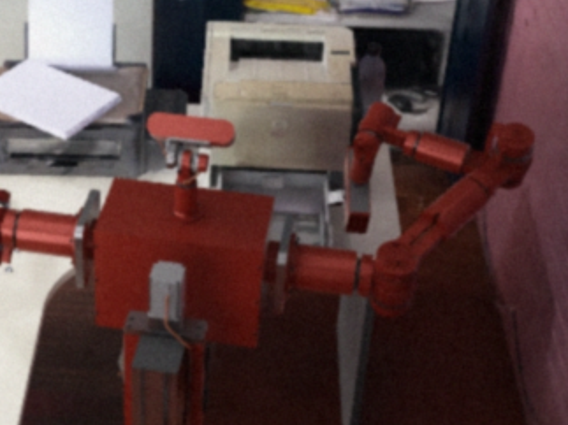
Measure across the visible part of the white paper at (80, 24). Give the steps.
Actual size ≈ 21.8 cm
Edges: (28, 23), (112, 25)
Size in pixels = sqrt((112 - 28)^2 + (25 - 23)^2) = 84 px
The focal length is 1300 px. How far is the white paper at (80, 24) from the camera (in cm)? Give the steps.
Depth = focal length * actual size / size in pixels = 1300 * 21.8 / 84 = 337.4 cm
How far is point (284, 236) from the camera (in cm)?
231.6
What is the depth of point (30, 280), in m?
2.911
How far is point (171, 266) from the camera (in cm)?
222.0
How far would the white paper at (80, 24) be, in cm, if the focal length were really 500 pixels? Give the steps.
Depth = focal length * actual size / size in pixels = 500 * 21.8 / 84 = 129.8 cm
